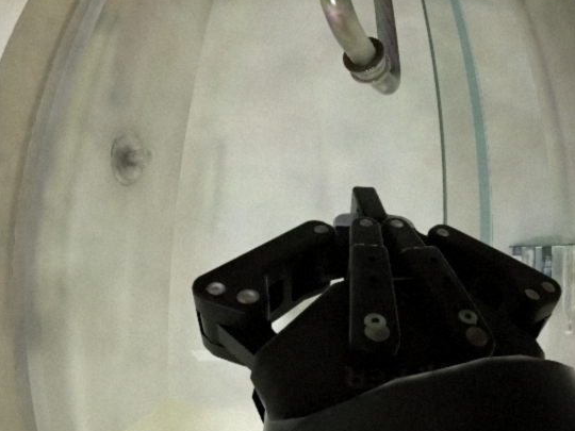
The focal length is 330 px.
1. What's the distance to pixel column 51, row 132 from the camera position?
0.594 metres
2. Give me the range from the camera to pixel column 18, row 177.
0.513 metres
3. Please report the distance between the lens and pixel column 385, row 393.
0.041 metres
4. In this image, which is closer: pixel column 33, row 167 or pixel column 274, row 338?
Pixel column 274, row 338
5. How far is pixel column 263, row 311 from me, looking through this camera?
0.086 metres
